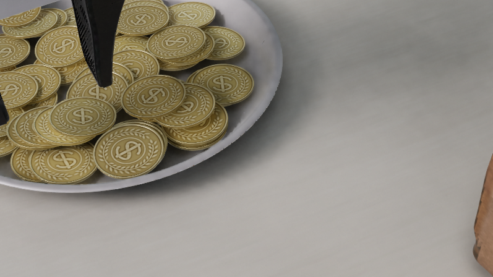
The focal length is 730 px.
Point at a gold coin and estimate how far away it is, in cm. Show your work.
Location: (125, 150)
Edge pixels: (93, 159), (163, 143)
Span in the image = √((163 − 93)² + (159 − 143)²) = 72 px
True span ≈ 3.4 cm
Distance from the camera = focal length × true span ÷ span in the image = 730 × 3.4 ÷ 72 = 34.5 cm
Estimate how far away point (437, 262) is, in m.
0.306
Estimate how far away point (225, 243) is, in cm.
32.0
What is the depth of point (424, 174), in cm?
34.4
